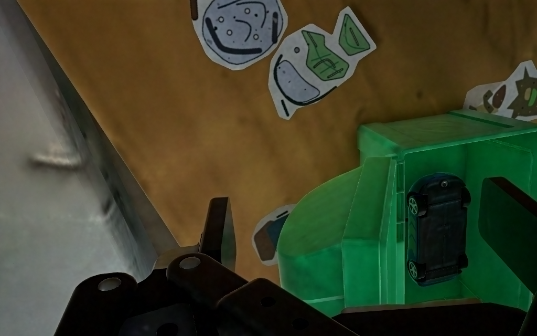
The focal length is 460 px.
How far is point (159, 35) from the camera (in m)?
0.227
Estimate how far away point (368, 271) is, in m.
0.139
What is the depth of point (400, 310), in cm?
9.4
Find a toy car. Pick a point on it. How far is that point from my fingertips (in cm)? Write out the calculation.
Where the fingertips would meet: at (349, 198), depth ≈ 16.9 cm
Toy car: at (434, 205), depth ≈ 25.7 cm
Forward = object depth - fingertip depth = 25.7 - 16.9 = 8.8 cm
Right of the fingertips ≈ 6.3 cm
Down from the fingertips ≈ 1.0 cm
Distance = √(forward² + right² + down²) = √(8.8² + 6.3² + 1.0²) = 10.9 cm
